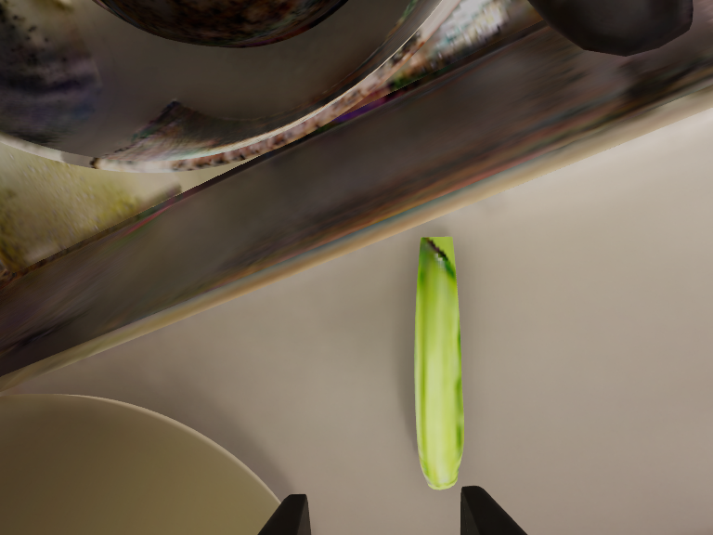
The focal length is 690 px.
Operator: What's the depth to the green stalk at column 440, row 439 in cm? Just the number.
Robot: 14.5
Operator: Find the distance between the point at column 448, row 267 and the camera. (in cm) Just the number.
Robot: 14.0
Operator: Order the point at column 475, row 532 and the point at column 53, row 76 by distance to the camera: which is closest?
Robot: point at column 475, row 532
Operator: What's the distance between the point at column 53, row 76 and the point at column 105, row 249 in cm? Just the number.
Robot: 8.7
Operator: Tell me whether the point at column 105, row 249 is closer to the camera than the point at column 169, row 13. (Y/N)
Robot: N
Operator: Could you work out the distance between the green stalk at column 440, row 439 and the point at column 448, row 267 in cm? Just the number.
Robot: 3.7
